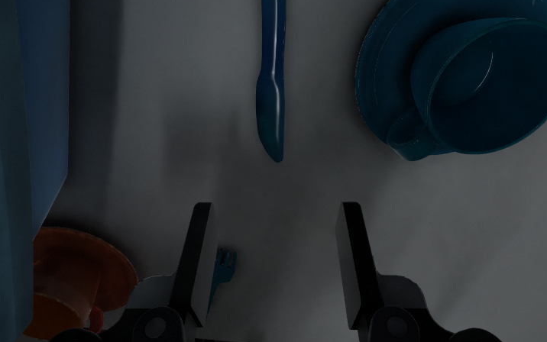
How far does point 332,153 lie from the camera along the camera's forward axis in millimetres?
202

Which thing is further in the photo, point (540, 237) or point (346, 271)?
point (540, 237)

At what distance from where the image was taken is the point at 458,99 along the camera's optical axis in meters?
0.17

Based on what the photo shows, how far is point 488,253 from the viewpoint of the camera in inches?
9.77

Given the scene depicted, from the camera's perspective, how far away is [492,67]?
0.538ft

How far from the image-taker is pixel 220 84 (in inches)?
7.07

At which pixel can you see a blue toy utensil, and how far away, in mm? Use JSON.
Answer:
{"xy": [270, 80], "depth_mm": 175}

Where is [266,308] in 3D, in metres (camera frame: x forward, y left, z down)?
(0.289, 0.007, 0.125)

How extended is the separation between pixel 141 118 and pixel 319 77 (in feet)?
0.35

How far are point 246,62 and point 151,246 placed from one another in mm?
161

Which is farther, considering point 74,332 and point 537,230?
point 537,230

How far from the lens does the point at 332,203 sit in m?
0.22

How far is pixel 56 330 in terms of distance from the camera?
0.790ft

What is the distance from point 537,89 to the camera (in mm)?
142

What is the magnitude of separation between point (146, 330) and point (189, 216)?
0.15 meters

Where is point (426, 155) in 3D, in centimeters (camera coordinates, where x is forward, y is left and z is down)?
(15.1, -7.3, -0.7)

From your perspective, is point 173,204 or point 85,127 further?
point 173,204

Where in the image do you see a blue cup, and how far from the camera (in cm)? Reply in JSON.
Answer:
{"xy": [458, 68], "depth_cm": 16.6}

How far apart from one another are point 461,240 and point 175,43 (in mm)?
240
